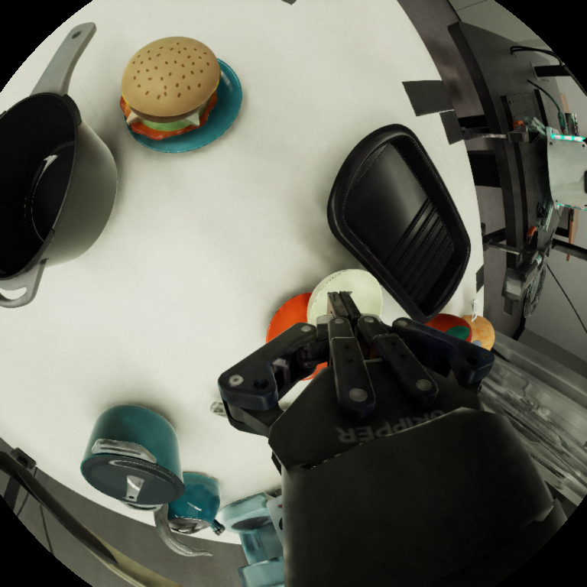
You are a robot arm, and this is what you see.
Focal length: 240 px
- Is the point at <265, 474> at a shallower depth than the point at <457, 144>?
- no
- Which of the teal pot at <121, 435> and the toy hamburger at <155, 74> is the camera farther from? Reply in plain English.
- Comparing the toy hamburger at <155, 74> and the teal pot at <121, 435>, the more distant object is the teal pot.
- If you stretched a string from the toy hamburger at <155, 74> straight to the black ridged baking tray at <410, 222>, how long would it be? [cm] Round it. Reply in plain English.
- The 3D distance between the toy hamburger at <155, 74> and the black ridged baking tray at <410, 222> comes to 29 centimeters.
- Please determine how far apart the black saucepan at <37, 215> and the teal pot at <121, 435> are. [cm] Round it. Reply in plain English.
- distance from the black saucepan at <37, 215> to the teal pot at <121, 435> is roughly 21 centimeters
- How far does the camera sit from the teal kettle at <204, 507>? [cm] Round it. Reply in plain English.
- The depth at the teal kettle at <204, 507> is 25 centimeters.
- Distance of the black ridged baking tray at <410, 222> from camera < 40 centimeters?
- yes
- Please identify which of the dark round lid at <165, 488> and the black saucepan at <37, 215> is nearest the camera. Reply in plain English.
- Of the dark round lid at <165, 488> and the black saucepan at <37, 215>, the camera is closer to the black saucepan.
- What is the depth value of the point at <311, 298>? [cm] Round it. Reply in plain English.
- The camera is separated from the point at <311, 298> by 21 centimeters.
